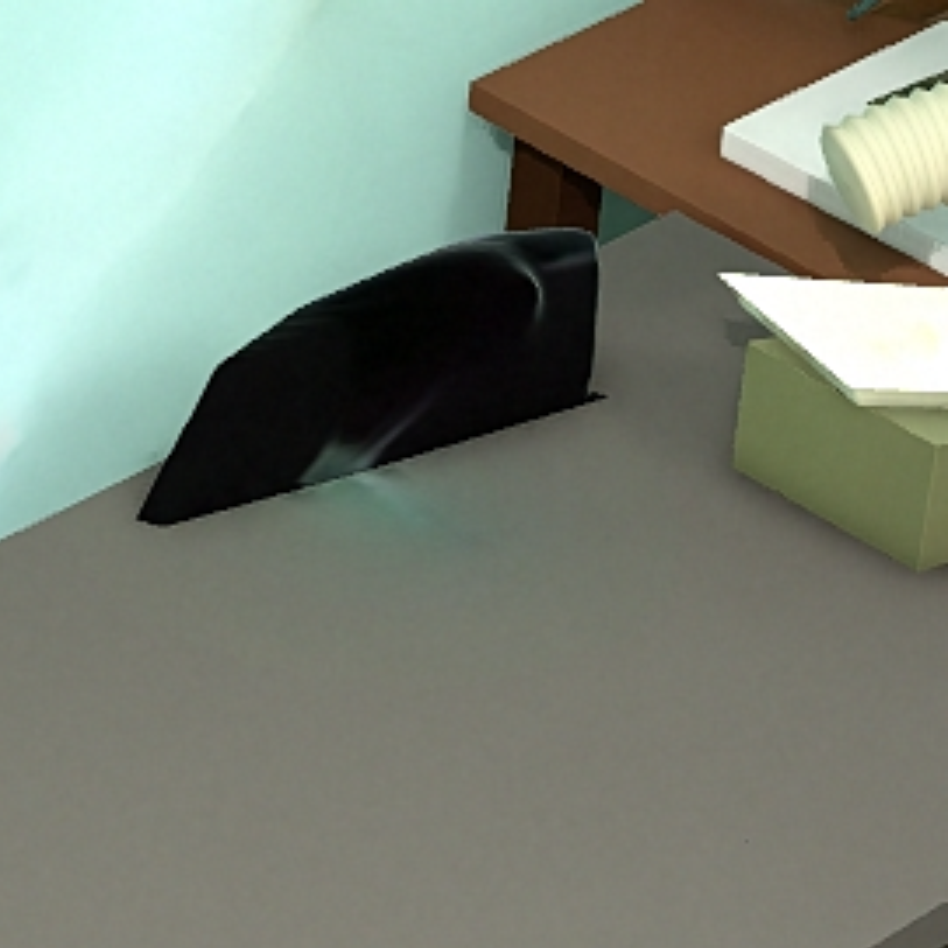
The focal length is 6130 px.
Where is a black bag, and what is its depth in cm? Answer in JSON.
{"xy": [379, 362], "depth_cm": 331.7}
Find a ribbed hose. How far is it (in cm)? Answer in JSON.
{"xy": [911, 138], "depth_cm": 330.8}
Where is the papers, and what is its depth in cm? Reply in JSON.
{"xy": [886, 362], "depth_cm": 325.3}
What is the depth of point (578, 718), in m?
3.133
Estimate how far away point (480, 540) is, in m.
3.265
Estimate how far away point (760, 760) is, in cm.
310.9
